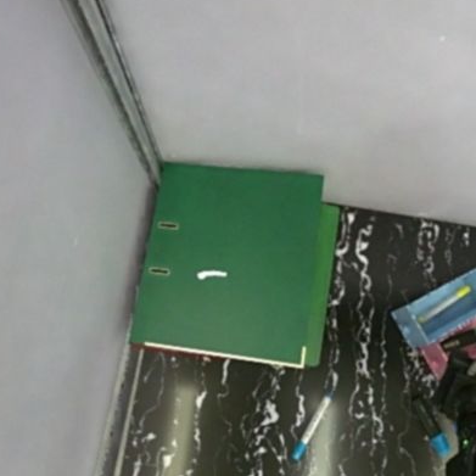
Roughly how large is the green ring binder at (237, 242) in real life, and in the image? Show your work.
Real span ≈ 31.9 cm
Endpoints: (222, 358), (248, 169)
Span in pixels = sqrt((248 - 222)^2 + (358 - 169)^2) = 191 px
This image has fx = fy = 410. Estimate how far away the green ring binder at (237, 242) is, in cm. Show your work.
Depth = focal length * real span / span in pixels = 410 * 31.9 / 191 = 68.5 cm
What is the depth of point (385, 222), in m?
0.83
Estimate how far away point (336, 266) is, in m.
0.80
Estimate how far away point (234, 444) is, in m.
0.71
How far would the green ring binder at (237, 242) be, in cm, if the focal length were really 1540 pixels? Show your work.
Depth = focal length * real span / span in pixels = 1540 * 31.9 / 191 = 257.2 cm
